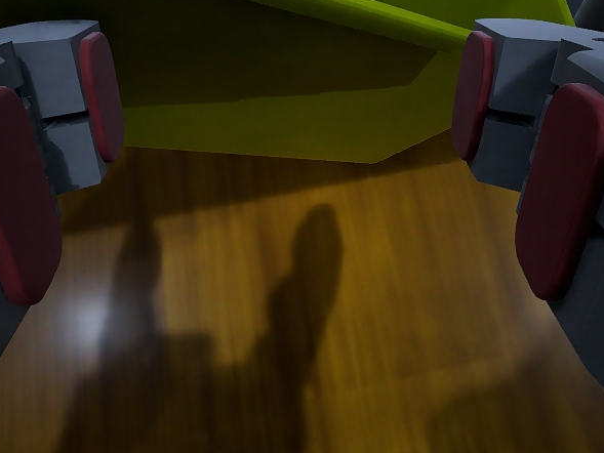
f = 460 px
**What's the depth of the spot at (83,401) in this frame in inches? Reply in plain English.**
The z-distance from the camera to the spot at (83,401) is 13.3 in.

**In this picture, how far from the camera is the spot at (573,419) in inches? Reply in plain English.**
The spot at (573,419) lies at roughly 10.6 in from the camera.

**Is the separation between the spot at (226,100) and the camera under 4 in?**
no

**What's the distance from my viewpoint to the spot at (89,89) in inches? Reply in plain English.**
Relative to the camera, the spot at (89,89) sits at a depth of 4.2 in.

**Work out whether the spot at (141,5) or the spot at (57,357) is the more distant one. Reply in plain English.**
Measured from the camera, the farther of the spot at (141,5) and the spot at (57,357) is the spot at (57,357).

**Report the depth value at the spot at (545,309). (Unit: inches) Reply in plain English.**
Seen from the camera, the spot at (545,309) lies at a depth of 11.2 in.

